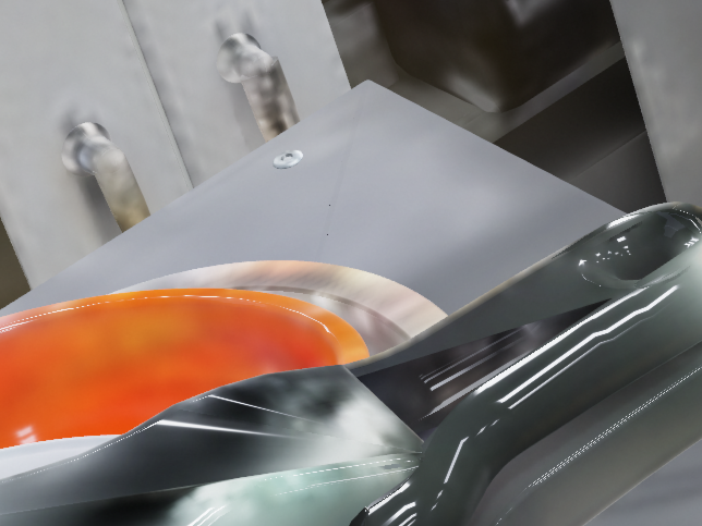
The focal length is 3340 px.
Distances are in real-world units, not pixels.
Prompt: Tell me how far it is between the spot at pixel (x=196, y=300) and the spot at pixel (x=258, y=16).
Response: 131.4 cm

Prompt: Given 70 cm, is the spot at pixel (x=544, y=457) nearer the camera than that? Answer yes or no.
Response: yes

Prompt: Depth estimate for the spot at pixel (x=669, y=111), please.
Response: 217.1 cm

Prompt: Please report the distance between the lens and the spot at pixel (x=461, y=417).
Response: 51.2 cm

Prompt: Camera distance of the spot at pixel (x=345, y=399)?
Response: 51.5 cm

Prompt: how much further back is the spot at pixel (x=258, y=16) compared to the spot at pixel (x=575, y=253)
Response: 142.6 cm

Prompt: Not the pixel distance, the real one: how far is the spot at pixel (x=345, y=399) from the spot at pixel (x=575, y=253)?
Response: 4.8 cm

